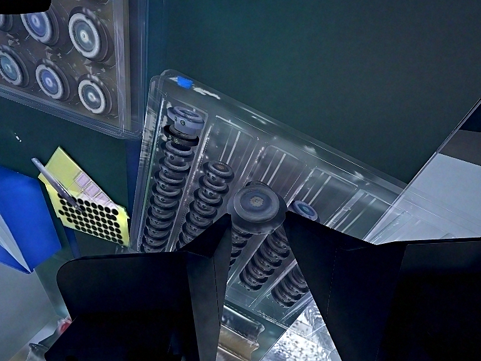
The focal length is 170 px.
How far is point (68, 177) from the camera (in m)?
0.281
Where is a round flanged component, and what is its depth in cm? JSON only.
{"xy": [190, 121], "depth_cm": 16.2}
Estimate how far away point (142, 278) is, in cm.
3.7
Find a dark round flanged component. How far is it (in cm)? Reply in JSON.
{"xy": [252, 202], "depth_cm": 10.8}
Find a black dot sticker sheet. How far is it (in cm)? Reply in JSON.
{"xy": [111, 224], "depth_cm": 30.9}
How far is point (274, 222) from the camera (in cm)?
10.0
